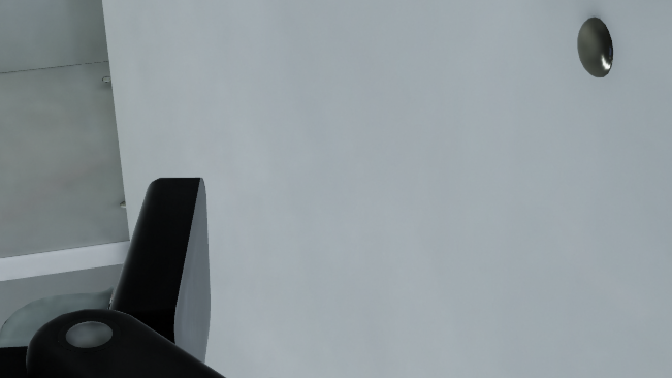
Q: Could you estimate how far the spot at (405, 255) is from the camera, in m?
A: It's 0.254 meters away.
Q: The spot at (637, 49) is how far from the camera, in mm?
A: It's about 151 millimeters away.
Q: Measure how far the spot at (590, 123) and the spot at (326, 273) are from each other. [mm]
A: Best guess: 161 millimeters.
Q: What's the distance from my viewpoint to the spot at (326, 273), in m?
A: Around 0.319 meters.
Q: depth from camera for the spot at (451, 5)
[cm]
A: About 20.6 centimeters.
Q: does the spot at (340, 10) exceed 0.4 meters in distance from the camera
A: No
